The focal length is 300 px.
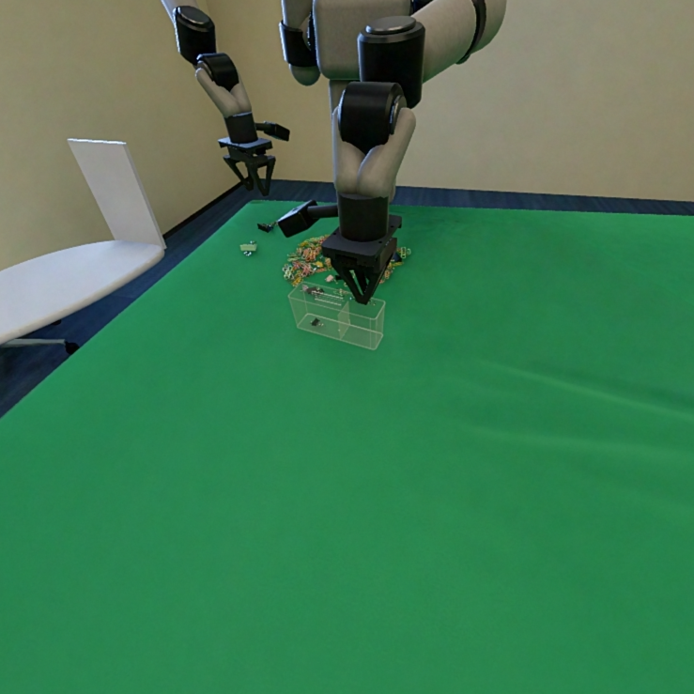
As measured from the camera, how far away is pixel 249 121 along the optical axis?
0.619 m

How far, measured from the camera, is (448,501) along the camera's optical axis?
12.15 inches

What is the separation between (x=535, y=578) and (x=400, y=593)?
0.127 m

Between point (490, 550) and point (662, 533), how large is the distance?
176 mm

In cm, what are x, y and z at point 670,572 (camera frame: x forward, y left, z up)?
(25.0, -30.5, -21.3)

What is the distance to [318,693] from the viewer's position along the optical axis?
0.221m

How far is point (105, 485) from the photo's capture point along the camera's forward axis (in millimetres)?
350

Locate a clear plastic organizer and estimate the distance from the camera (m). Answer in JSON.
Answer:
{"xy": [314, 301], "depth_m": 0.515}

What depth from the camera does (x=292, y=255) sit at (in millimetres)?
674

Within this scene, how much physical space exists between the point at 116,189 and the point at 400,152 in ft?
4.859

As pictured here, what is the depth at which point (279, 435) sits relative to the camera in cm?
37.9

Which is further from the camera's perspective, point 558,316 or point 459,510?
point 558,316

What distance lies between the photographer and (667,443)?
1.090ft

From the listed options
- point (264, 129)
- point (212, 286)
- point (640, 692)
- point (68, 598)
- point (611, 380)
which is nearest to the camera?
point (640, 692)

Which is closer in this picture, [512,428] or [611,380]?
[512,428]

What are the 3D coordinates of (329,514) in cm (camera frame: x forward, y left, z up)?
(31.0, 1.5, -18.1)

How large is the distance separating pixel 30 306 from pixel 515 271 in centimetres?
155.5

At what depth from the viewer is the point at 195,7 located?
58.3cm
